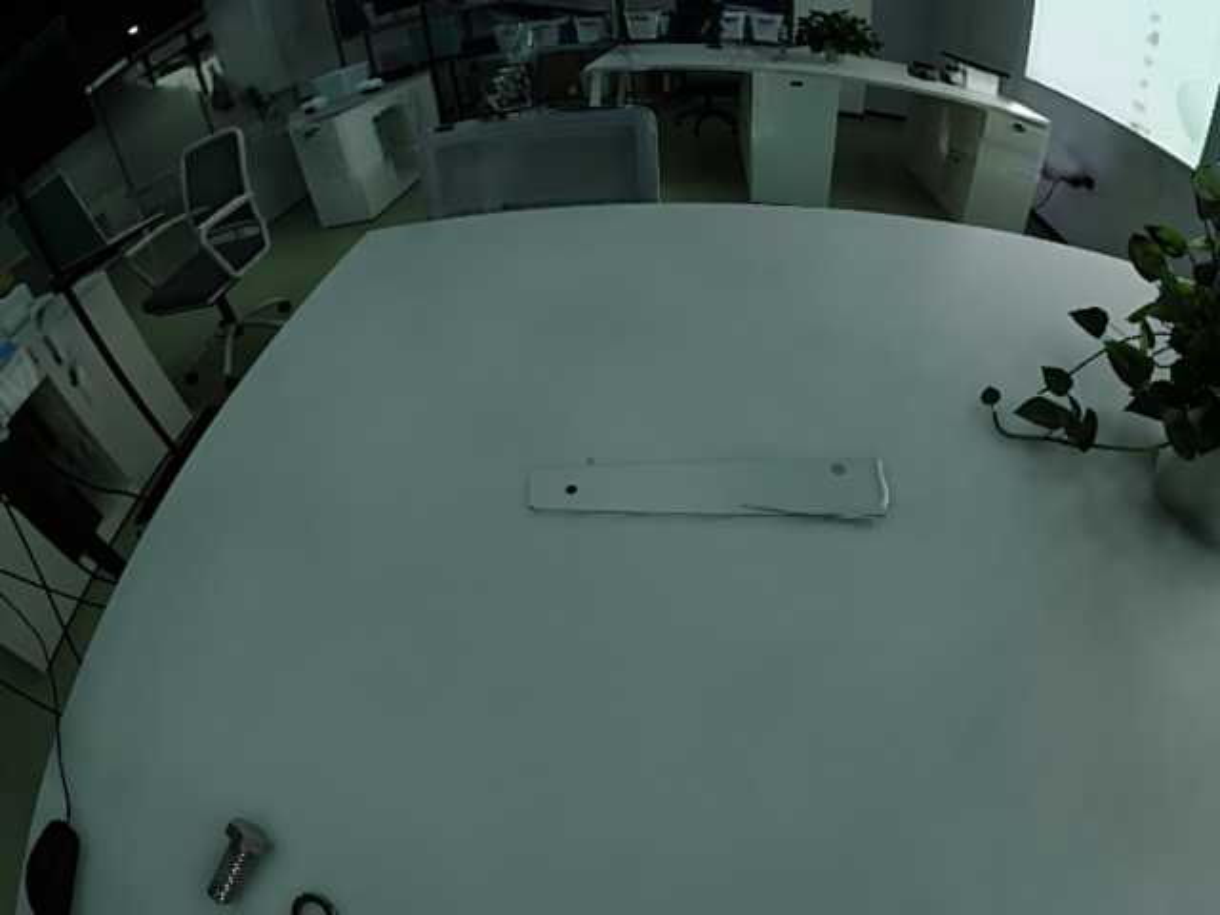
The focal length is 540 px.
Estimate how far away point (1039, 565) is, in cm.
34.0
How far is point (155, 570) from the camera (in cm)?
40.4
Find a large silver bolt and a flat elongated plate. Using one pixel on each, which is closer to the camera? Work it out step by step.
Large silver bolt: pixel (225, 879), depth ≈ 21.4 cm
Flat elongated plate: pixel (786, 487), depth ≈ 41.6 cm
Comparison: 21.4 < 41.6
Closer: large silver bolt
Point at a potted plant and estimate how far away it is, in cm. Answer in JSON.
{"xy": [1180, 488], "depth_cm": 32.7}
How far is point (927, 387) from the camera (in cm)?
48.4
